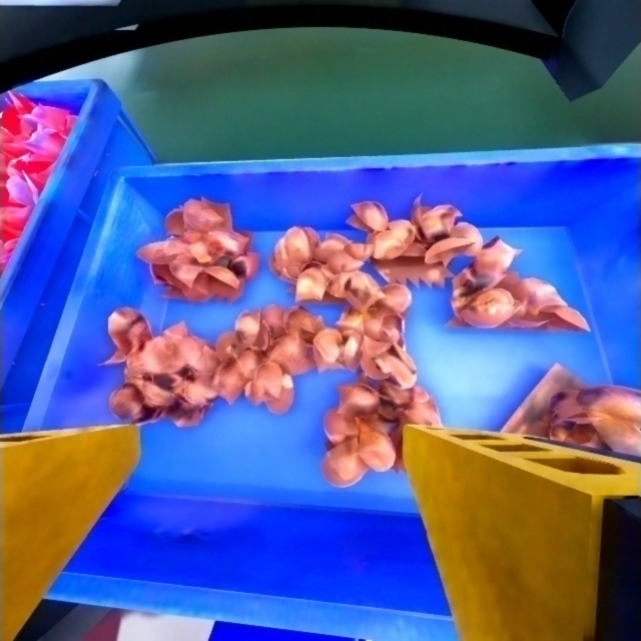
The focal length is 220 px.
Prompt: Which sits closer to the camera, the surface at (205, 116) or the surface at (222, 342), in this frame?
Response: The surface at (222, 342)

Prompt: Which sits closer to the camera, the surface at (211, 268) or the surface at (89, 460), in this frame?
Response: The surface at (89, 460)

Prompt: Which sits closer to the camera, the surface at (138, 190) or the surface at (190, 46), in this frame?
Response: The surface at (138, 190)

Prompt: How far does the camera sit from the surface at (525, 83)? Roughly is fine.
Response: 30 cm

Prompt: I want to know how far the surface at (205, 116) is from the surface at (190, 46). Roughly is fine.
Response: 17 cm

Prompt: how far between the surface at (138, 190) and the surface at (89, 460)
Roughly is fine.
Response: 22 cm

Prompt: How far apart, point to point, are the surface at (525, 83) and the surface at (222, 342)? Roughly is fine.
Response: 51 cm

